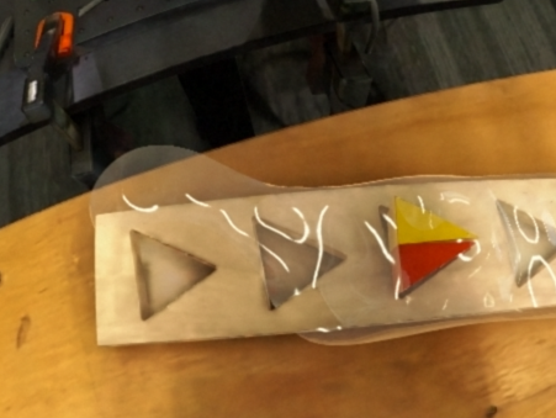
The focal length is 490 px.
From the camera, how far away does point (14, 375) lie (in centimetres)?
19.3

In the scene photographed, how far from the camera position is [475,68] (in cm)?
114.9

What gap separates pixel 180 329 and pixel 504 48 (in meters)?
1.260

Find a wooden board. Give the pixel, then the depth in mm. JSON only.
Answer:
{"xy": [387, 276], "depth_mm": 166}

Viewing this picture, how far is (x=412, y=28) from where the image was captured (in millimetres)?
1191

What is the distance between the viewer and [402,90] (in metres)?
1.139

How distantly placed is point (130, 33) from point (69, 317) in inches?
10.15

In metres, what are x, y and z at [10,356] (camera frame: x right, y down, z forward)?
(-0.123, 0.062, 0.195)

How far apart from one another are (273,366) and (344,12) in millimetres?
248

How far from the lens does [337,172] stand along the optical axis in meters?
0.208

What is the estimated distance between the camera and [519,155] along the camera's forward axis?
0.206 meters

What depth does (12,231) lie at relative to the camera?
0.695ft

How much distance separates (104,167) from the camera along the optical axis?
421 millimetres

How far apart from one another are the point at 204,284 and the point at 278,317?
0.100ft

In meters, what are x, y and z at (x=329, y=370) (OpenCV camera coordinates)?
(0.020, 0.063, 0.185)
